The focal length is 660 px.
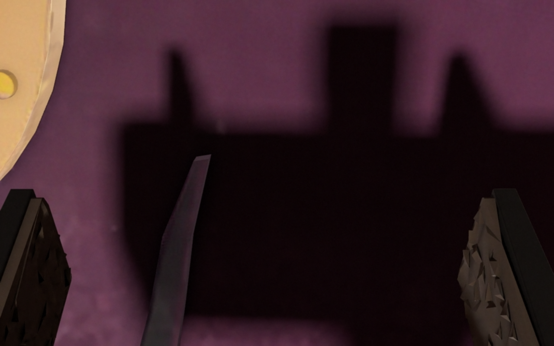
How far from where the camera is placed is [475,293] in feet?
0.404

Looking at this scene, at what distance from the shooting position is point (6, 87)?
0.687 feet

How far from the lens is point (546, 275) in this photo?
0.349 ft

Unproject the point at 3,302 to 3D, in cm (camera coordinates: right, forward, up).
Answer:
(-4.3, 10.4, -2.0)

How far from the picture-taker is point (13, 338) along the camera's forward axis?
0.106 m

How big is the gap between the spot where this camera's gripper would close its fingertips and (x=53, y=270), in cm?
4.0

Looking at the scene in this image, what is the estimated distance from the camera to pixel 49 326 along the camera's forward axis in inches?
4.82

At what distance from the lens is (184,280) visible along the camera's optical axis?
0.234 meters

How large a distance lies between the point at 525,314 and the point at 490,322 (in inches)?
0.54

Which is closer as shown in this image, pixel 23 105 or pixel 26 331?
pixel 26 331

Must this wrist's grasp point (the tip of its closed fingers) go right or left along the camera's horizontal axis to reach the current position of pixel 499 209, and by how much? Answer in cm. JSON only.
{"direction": "right", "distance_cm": 4.2}

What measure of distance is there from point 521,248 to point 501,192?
0.013 m

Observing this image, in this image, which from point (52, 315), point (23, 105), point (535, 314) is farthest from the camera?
point (23, 105)

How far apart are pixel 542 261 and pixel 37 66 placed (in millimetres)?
164

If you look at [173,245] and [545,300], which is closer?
[545,300]

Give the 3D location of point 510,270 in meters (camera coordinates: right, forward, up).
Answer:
(0.038, 0.108, -0.016)

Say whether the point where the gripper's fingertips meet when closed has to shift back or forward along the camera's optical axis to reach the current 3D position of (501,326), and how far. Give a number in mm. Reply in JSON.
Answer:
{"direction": "back", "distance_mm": 19}

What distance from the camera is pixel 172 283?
0.772ft

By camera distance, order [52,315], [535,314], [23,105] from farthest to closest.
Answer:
[23,105] > [52,315] > [535,314]

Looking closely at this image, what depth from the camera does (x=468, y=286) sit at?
12.9 cm

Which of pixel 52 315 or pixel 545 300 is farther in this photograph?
pixel 52 315

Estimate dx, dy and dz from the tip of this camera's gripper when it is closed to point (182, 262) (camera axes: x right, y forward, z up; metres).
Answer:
(-0.031, 0.103, -0.019)

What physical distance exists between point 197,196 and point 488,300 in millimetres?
127

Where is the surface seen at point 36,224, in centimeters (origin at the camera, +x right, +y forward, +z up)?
(-4.2, 11.7, -0.9)

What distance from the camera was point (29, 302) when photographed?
4.43 inches

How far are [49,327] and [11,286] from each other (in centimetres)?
1.9
